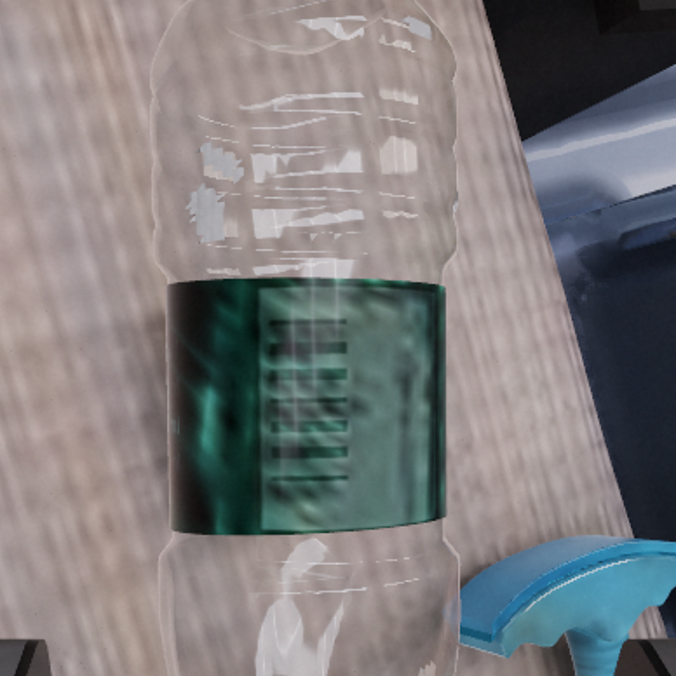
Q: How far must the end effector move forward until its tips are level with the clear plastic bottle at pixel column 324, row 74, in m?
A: 0.06 metres
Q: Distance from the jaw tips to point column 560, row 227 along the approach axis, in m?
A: 0.35 metres
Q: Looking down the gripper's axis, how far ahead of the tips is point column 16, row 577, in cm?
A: 6 centimetres
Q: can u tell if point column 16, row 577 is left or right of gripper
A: left
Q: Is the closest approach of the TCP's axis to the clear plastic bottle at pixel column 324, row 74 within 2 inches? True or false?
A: false
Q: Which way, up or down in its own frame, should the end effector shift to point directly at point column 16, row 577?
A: down
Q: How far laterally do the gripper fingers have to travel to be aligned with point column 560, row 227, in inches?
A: right 6 inches
